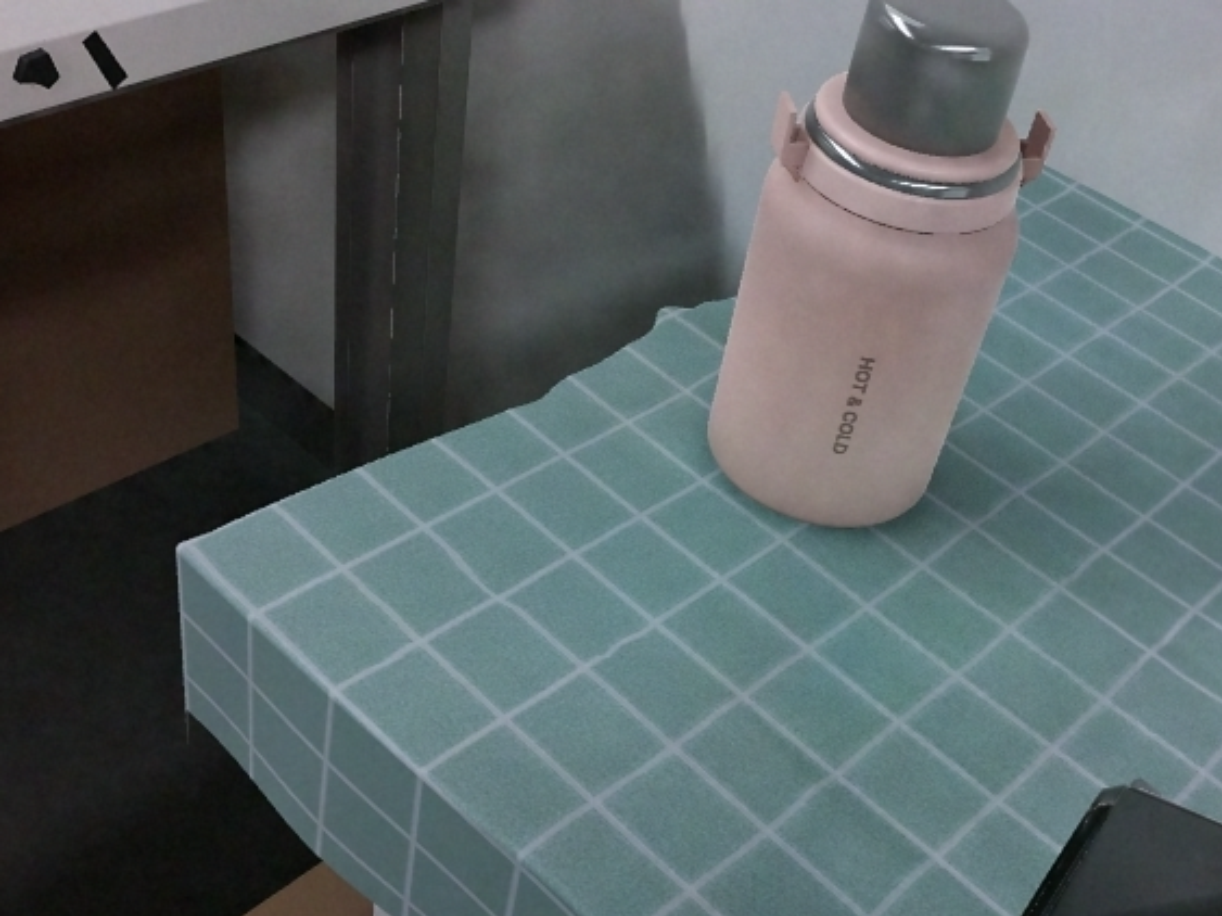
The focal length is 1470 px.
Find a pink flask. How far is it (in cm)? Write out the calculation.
Pixel: (841, 248)
Endpoints: (742, 276), (986, 329)
Apparent size = √((986 − 742)² + (329 − 276)²) = 250 px
Actual size ≈ 10.2 cm
Distance = focal length × actual size ÷ apparent size = 1470 × 10.2 ÷ 250 = 60.0 cm
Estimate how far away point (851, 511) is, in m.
0.638
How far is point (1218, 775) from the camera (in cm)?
58.0
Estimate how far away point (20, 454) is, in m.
1.508
